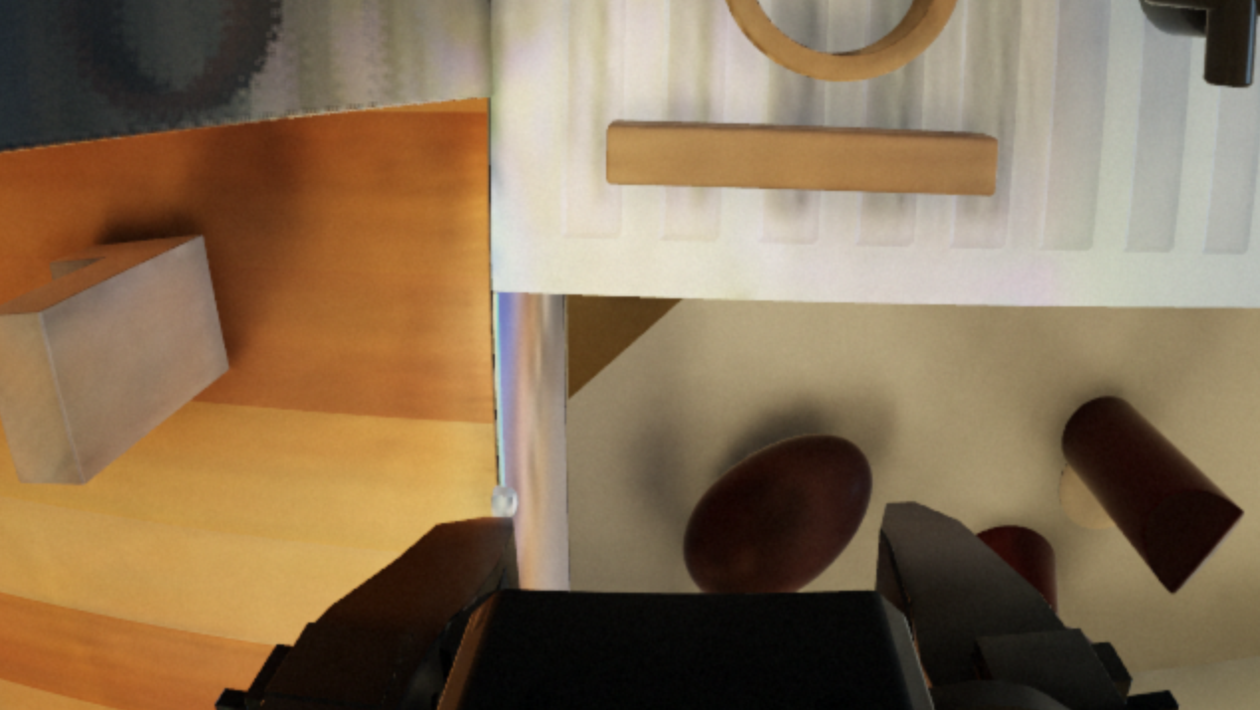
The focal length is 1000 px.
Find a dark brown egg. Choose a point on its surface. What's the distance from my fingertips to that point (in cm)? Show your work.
Where the fingertips would meet: at (694, 564), depth ~ 12.8 cm
Dark brown egg: at (797, 518), depth ~ 25.1 cm
Ahead = object depth - fingertip depth = 25.1 - 12.8 = 12.3 cm
Right of the fingertips ~ 2.6 cm
Down from the fingertips ~ 3.1 cm
Distance = sqrt(ahead**2 + right**2 + down**2) = sqrt(12.3**2 + 2.6**2 + 3.1**2) = 12.9 cm
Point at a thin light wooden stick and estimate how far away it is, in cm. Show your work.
Location: (754, 154)
Edges: (606, 151), (997, 163)
Span in the image = sqrt((997 - 606)**2 + (163 - 151)**2) = 391 px
Actual span ~ 6.7 cm
Distance from the camera = focal length * actual span / span in the image = 1000 * 6.7 / 391 = 17.1 cm
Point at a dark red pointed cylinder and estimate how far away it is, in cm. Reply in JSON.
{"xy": [1161, 490], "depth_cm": 22.6}
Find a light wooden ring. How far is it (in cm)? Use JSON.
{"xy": [889, 52], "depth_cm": 15.9}
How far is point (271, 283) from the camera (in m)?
0.182
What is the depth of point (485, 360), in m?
0.185
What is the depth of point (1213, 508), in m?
0.215
